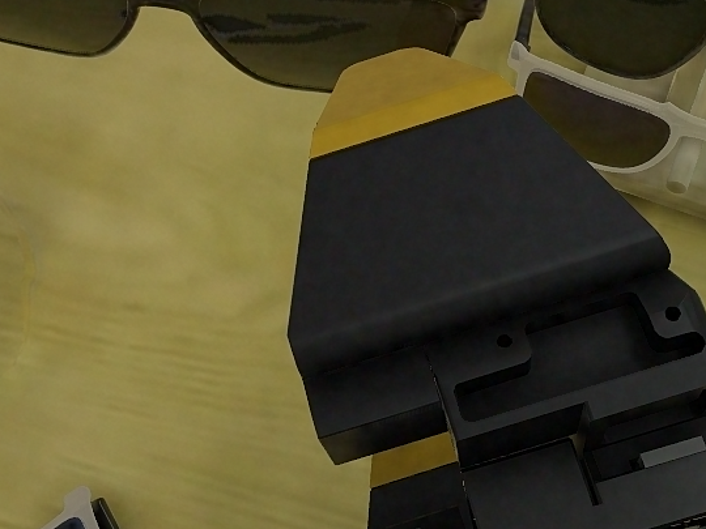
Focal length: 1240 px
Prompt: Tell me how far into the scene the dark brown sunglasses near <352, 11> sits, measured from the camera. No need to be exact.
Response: 0.28 m

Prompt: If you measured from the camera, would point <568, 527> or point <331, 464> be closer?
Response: point <568, 527>

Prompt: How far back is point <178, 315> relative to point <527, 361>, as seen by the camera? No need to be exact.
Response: 0.30 m

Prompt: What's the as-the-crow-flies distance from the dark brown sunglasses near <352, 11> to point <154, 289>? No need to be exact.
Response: 0.25 m

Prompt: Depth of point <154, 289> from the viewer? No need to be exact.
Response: 0.50 m

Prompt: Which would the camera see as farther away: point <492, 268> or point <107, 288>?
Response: point <107, 288>

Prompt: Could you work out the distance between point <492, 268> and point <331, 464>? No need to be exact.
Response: 0.28 m

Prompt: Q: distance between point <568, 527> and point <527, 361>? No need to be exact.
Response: 0.03 m

